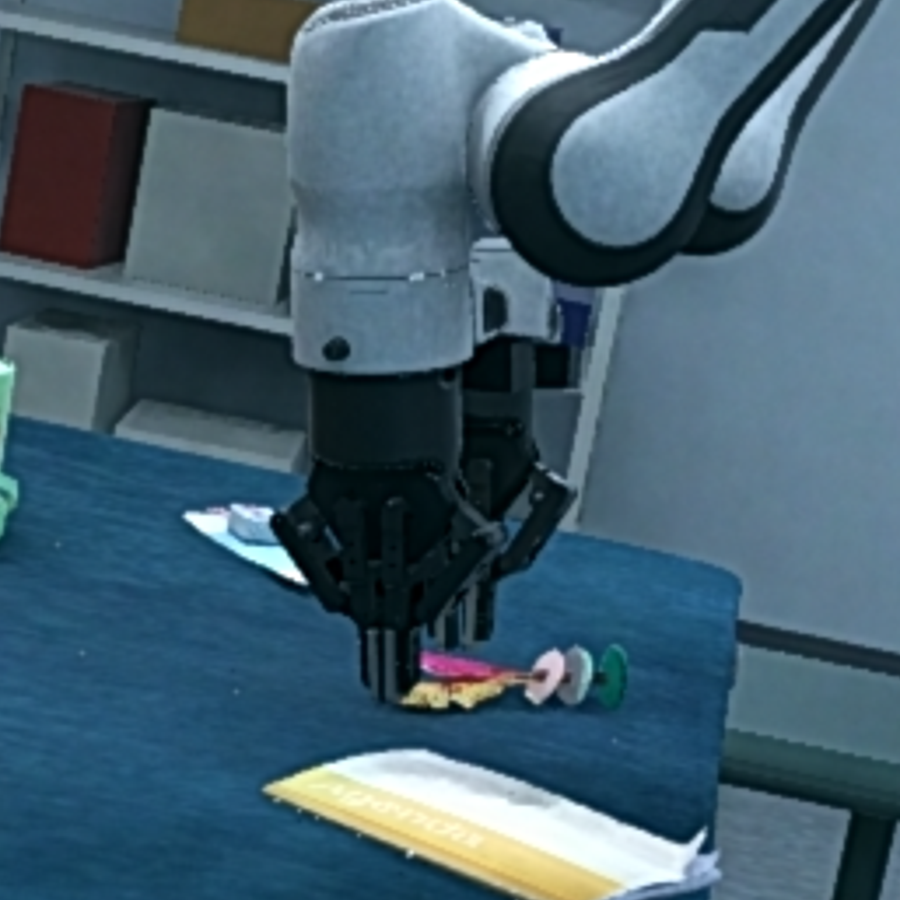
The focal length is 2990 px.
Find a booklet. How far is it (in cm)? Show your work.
Position in the image: (442, 817)
Edge pixels: (294, 775), (681, 892)
Apparent span = √((681 - 294)² + (892 - 775)²) = 404 px
Real span ≈ 22.5 cm
Distance = focal length · real span / apparent span = 2990 · 22.5 / 404 = 166.5 cm
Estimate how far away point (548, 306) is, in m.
1.689
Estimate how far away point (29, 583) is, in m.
2.021
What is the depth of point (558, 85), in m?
1.345
